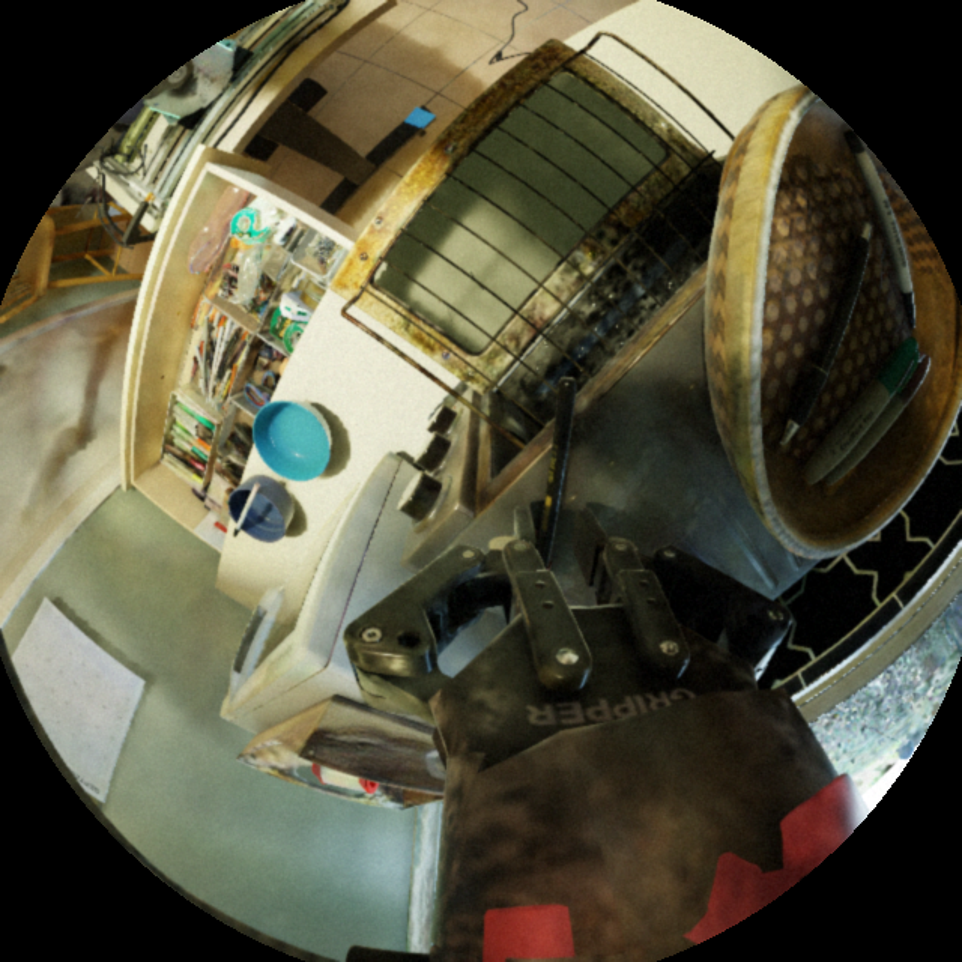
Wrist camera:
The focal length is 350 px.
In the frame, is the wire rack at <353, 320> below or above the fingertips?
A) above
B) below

A

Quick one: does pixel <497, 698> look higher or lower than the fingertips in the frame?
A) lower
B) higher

A

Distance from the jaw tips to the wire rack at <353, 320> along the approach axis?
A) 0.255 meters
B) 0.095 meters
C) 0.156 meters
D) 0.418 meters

B

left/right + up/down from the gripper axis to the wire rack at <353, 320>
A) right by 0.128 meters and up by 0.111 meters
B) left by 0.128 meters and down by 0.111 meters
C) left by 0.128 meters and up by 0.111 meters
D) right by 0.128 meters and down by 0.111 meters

C

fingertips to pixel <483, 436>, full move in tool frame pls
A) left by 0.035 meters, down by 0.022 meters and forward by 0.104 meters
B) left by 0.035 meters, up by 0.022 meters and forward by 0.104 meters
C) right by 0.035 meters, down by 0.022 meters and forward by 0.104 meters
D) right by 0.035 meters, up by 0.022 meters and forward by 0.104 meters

B

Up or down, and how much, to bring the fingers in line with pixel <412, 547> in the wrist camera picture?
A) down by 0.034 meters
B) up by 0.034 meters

A

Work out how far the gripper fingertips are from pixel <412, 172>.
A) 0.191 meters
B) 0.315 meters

B

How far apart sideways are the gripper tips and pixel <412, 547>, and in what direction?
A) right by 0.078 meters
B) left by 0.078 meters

B

